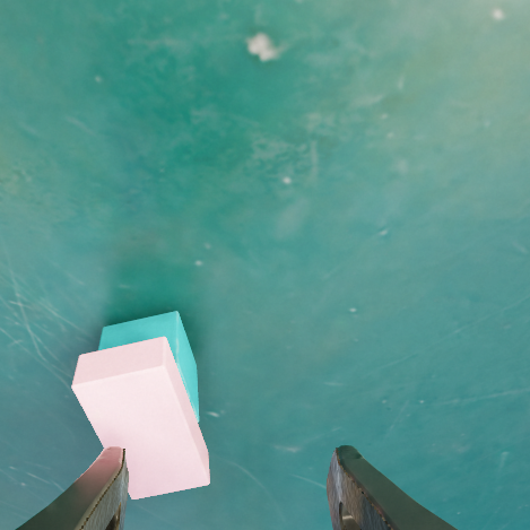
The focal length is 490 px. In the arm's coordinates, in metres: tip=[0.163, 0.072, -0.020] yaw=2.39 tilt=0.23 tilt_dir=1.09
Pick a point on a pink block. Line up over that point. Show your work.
Pink block: at (145, 375)
Spot straight below the gripper: (211, 300)
Error right in the image ≈ -0.022 m
Error up in the image ≈ 0.006 m, ignoring height (the point only appears below the landing spot because of the viewpoint)
Image right, in the arm's axes = (cos(yaw), sin(yaw)) = (cos(2.39), sin(2.39)) = (-0.731, 0.683)
Image up, in the arm's axes = (-sin(yaw), cos(yaw)) = (-0.683, -0.731)
Move = error right × image right + error up × image up = -0.022 × (-0.731, 0.683) + 0.006 × (-0.683, -0.731) = (0.012, -0.019) m
Goal = tip + move = (0.163, 0.072) + (0.012, -0.019) = (0.175, 0.053) m
Distance to move = √(0.012² + (-0.019)²) = 0.022 m
Lined up before moving (within 0.02 m)? 0.022 ≥ 0.02, so no
